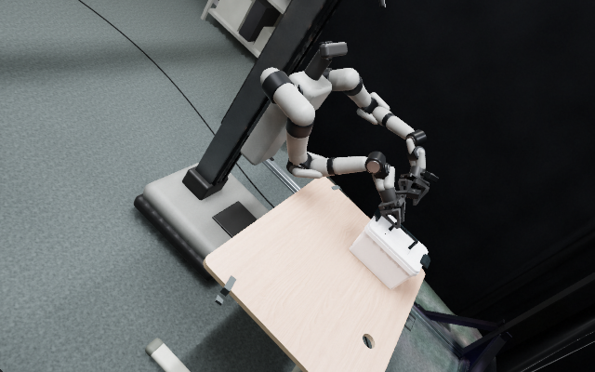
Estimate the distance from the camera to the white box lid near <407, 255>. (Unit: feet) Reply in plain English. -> Estimated at 4.7 ft.
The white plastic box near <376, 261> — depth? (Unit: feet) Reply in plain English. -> Around 4.8 ft.
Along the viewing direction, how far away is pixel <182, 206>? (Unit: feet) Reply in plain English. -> I'd say 5.7 ft.
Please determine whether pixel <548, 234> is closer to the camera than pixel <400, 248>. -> no
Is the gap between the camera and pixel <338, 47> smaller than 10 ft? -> yes
